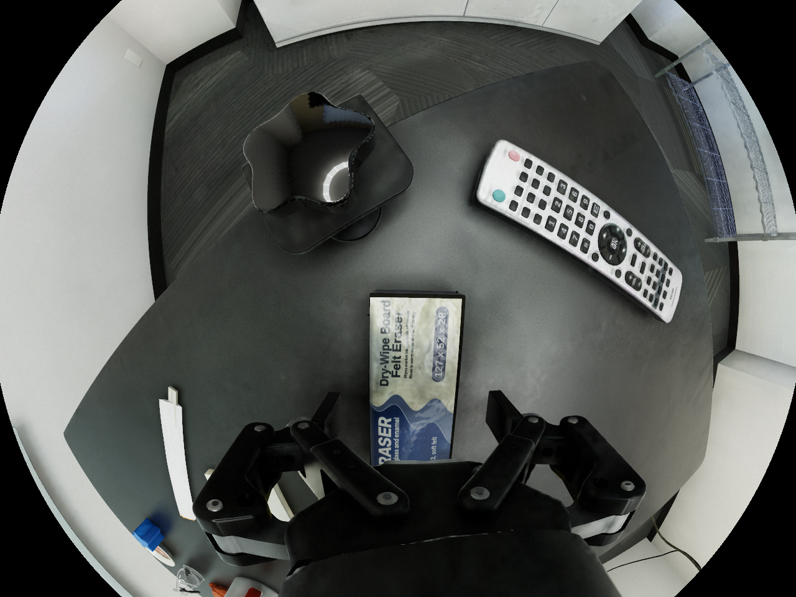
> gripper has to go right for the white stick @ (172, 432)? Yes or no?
No.
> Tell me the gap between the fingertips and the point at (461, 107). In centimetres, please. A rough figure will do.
About 20 centimetres.
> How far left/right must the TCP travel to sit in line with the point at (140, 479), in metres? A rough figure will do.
0.35 metres to the left.
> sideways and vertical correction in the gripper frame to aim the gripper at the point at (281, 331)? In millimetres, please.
89 millimetres to the left, then 39 millimetres up.
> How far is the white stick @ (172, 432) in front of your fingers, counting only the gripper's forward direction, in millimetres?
About 12 millimetres.
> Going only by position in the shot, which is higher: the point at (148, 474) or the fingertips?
The fingertips.
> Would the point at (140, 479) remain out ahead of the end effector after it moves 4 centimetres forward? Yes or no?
No.
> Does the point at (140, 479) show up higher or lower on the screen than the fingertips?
Lower.
